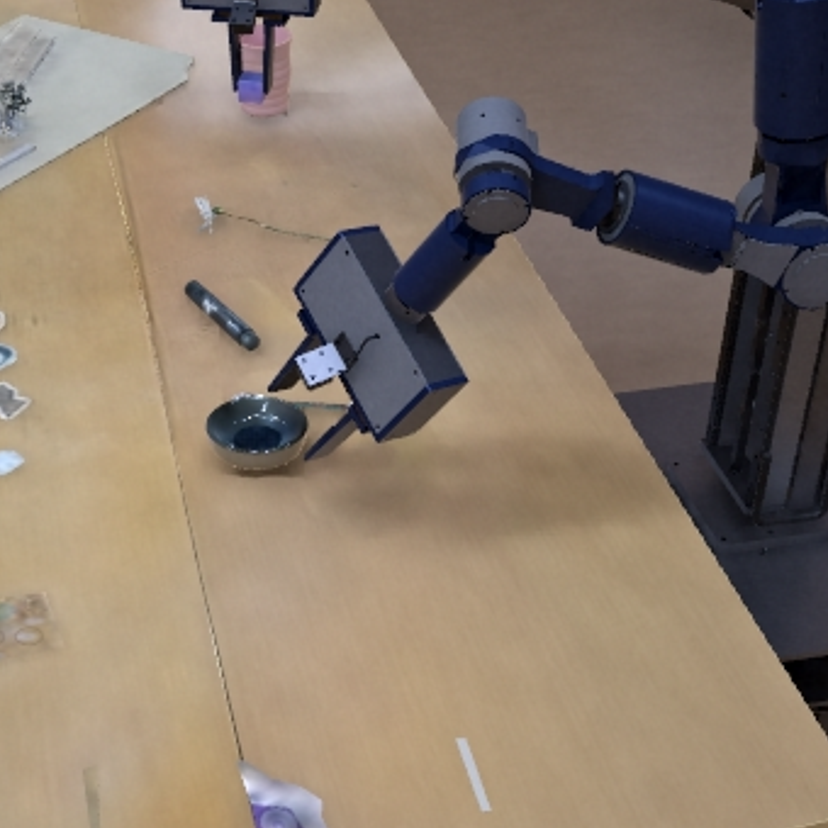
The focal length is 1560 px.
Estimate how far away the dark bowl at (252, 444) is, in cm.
141.8
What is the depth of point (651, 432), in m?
2.07
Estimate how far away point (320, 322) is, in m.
1.28
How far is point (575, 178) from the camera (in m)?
1.16
